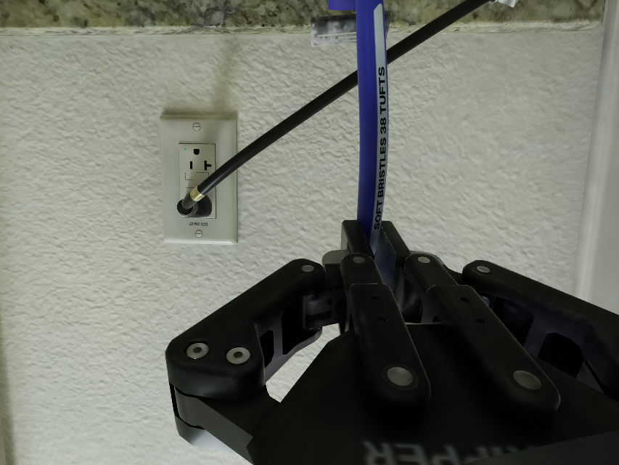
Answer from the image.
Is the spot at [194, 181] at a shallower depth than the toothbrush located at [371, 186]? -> No.
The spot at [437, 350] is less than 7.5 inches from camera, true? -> Yes.
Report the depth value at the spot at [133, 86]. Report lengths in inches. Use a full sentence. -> The spot at [133, 86] appears at a camera distance of 12.8 inches.
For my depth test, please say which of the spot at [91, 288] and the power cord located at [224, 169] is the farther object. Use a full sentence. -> Between the spot at [91, 288] and the power cord located at [224, 169], the one lying at greater depth is the spot at [91, 288].
